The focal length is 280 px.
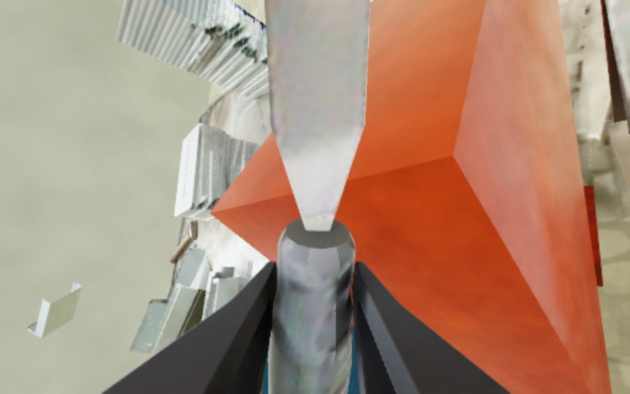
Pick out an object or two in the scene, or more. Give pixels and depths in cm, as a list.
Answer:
- chisel (325, 97): 7.9 cm

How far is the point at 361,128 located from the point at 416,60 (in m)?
0.17

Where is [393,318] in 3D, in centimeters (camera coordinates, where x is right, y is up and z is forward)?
(1.9, -3.0, 7.0)

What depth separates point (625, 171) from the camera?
0.68 metres

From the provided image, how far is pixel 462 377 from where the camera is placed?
0.168 ft

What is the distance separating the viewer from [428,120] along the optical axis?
0.14m

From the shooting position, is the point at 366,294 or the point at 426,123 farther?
the point at 426,123

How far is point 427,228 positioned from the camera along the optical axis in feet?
0.53

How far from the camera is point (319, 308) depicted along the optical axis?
92 mm

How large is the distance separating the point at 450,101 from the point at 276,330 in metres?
0.13

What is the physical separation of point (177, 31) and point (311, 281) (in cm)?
70.2

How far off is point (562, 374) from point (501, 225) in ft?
0.64

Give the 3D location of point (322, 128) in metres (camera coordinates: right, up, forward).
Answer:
(0.002, 0.020, 0.083)

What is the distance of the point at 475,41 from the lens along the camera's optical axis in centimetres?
17.1

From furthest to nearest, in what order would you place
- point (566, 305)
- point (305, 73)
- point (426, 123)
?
point (566, 305) → point (426, 123) → point (305, 73)

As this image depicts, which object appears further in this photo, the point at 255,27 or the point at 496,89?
the point at 255,27

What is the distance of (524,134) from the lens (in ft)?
0.72

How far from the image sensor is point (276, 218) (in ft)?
0.79
